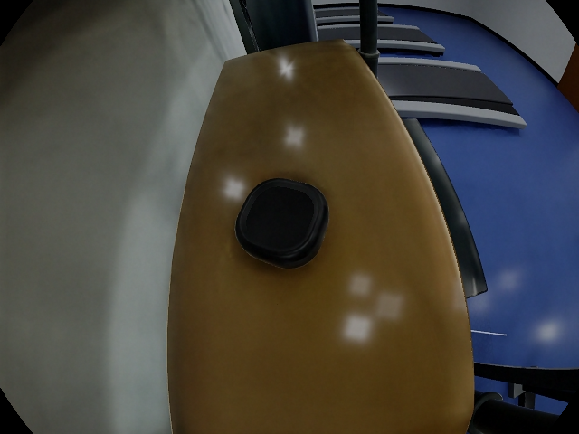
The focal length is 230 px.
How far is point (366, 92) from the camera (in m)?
0.210
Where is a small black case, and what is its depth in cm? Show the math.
Pixel: (279, 212)
Edge pixels: (242, 206), (324, 237)
Size in pixels = √((324 − 242)² + (237 − 206)²) = 88 px
Physical size ≈ 5.4 cm
Distance = focal length × physical size ÷ size in pixels = 230 × 5.4 ÷ 88 = 14.1 cm
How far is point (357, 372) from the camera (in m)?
0.107
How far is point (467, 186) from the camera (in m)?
1.135
